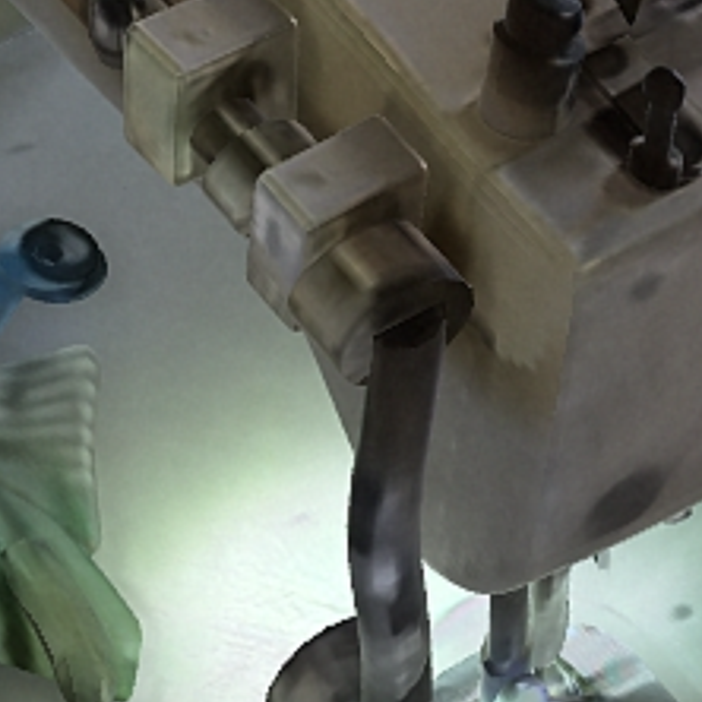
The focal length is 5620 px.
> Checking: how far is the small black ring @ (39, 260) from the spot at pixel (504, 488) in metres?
0.26 m.
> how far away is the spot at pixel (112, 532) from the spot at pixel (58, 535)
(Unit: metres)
0.02 m.
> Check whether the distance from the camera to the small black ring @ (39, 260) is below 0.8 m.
No.
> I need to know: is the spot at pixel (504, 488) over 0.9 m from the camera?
Yes.
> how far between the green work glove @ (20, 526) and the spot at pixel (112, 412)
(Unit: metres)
0.06 m.
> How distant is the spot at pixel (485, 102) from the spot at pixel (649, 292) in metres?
0.06 m.
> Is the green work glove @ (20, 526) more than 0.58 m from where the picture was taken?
Yes.
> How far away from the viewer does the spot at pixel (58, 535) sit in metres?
1.43 m.
